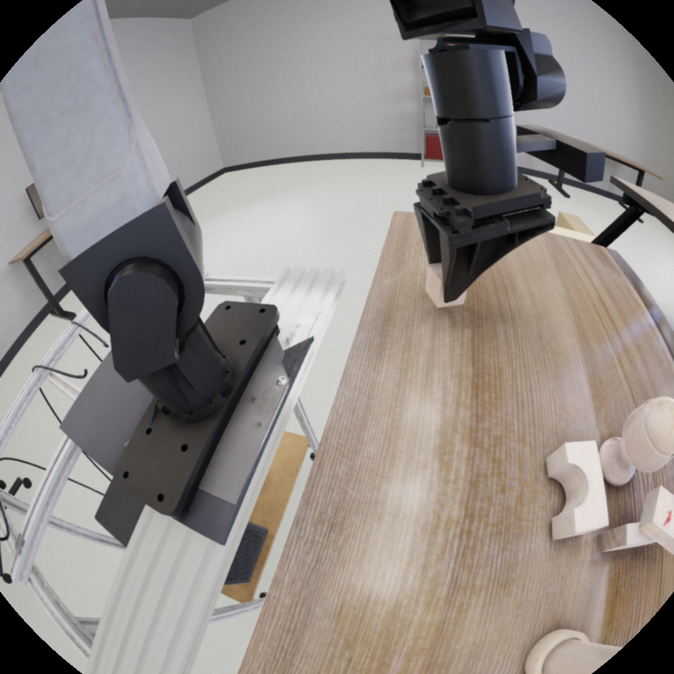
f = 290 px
Looking at this photo, what's the depth of the wooden egg cup at pixel (628, 451)? (Unit: inches)
Answer: 4.4 inches
Which is at less depth: the wooden cube at pixel (434, 290) or the light wooden arch block at pixel (588, 480)?
Answer: the light wooden arch block
how far away is point (484, 371) from the camera in this shot
(Unit: inches)
Answer: 8.8 inches
Is point (106, 443) farther from the camera than point (464, 575), or is it the other way around?
Answer: point (106, 443)
Could you estimate how far point (490, 324) is from the camera? (Unit: inches)
Answer: 10.2 inches
What depth would a depth sensor at the camera report for point (429, 362)? (Unit: inches)
Answer: 9.4 inches
Compute the depth of point (183, 272) in camera coordinates. (Unit: inches)
Answer: 4.7 inches
How far off is point (402, 428) from whoever took this picture? (Unit: inches)
Answer: 7.9 inches
